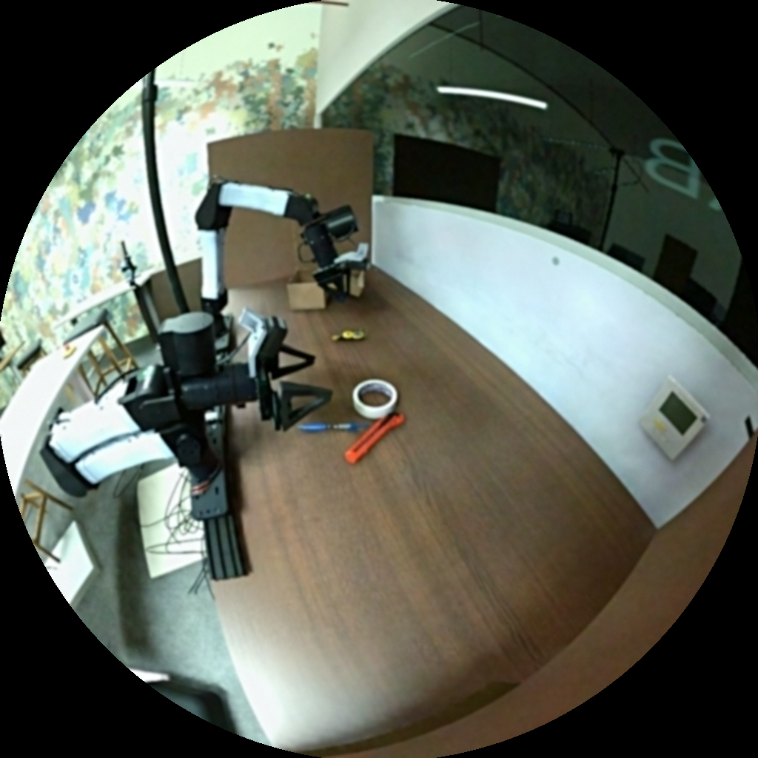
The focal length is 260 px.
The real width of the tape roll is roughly 8.8 cm.
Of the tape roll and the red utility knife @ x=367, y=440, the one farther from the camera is the tape roll.
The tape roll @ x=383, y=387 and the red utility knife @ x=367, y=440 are 14.6 cm apart.
